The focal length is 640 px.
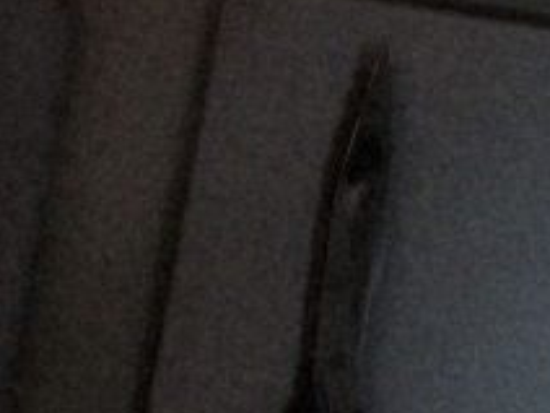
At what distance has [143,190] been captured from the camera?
27.7 centimetres

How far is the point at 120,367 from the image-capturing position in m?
0.28

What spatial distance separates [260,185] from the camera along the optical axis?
0.26m

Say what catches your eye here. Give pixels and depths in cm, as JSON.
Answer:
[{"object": "large scissors", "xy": [348, 294], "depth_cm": 24.4}]

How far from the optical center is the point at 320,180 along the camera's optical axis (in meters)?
0.26

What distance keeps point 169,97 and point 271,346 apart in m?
0.11

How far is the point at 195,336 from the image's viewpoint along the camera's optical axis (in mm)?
260

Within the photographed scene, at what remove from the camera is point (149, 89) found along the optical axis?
277 millimetres

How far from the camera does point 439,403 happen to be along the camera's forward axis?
24.9cm

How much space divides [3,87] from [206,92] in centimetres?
7.5

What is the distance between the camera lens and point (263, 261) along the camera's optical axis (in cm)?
25.8

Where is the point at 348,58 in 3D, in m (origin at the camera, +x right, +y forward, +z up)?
(0.031, 0.256, 0.060)

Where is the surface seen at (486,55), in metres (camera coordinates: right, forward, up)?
(0.086, 0.249, 0.061)

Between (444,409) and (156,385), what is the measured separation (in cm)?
11.5
